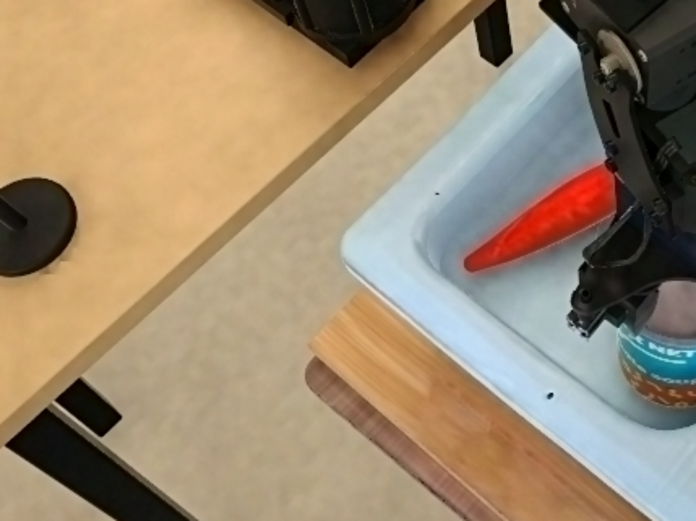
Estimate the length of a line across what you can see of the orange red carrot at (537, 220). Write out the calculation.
True size: about 2.4 cm
Endpoints: (530, 206), (551, 244)
Size in the image = sqrt((551 - 530)^2 + (244 - 206)^2) = 43 px
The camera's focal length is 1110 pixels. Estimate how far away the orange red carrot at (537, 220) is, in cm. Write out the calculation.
Depth = focal length * true size / size in the image = 1110 * 2.4 / 43 = 62.0 cm
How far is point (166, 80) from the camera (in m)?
0.793
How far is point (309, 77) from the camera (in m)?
0.776
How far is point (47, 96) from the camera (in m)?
0.800
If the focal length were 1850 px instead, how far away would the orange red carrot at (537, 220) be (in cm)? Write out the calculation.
Depth = focal length * true size / size in the image = 1850 * 2.4 / 43 = 103.3 cm
